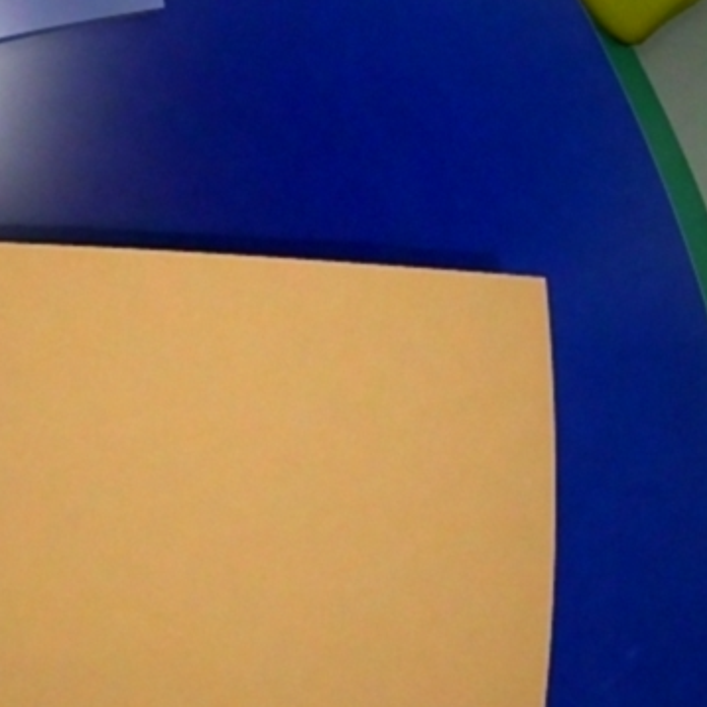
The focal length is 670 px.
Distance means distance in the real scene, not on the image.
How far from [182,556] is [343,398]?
0.064 metres

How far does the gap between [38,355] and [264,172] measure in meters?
0.114

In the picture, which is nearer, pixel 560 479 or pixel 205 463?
pixel 205 463

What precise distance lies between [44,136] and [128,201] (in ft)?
0.108

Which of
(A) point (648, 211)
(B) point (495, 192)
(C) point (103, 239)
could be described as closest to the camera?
(C) point (103, 239)

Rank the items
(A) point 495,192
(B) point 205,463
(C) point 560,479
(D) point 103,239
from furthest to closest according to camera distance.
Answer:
(A) point 495,192
(C) point 560,479
(D) point 103,239
(B) point 205,463

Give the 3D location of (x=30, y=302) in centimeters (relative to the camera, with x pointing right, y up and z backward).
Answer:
(-7.5, 1.1, -14.4)

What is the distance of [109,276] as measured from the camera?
15.8 centimetres

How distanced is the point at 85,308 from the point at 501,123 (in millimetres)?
271

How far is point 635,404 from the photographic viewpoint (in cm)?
33.6

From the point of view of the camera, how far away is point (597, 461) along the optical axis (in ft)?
0.971

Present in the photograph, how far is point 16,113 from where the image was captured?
0.173 metres

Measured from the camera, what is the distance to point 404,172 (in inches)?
10.88

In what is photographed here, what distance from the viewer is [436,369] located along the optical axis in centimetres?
21.2

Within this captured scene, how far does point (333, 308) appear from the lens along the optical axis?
0.196 meters

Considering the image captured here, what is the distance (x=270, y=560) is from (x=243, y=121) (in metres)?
0.152

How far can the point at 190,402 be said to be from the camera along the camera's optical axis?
0.160m

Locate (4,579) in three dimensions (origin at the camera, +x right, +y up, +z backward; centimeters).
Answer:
(-7.0, -4.8, -12.1)

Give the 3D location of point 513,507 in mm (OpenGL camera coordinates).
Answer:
(53, -50, -213)

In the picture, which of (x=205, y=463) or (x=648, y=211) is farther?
(x=648, y=211)

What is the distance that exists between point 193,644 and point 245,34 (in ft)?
0.728

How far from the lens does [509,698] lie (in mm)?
188
